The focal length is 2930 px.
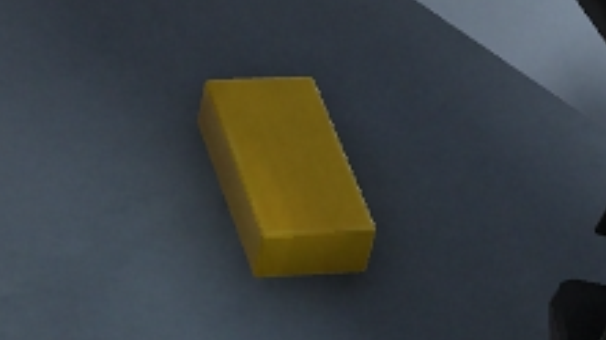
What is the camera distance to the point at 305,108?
30.22 inches

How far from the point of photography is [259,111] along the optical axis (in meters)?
0.763

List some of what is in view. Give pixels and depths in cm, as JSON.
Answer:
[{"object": "golden yellow block", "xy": [264, 132], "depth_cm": 75.7}]

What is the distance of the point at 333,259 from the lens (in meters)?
0.739

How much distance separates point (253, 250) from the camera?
0.735m

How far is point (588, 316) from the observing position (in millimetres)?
609

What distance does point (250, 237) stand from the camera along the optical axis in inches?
29.01

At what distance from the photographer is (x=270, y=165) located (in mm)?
747

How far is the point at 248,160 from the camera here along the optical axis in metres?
0.747
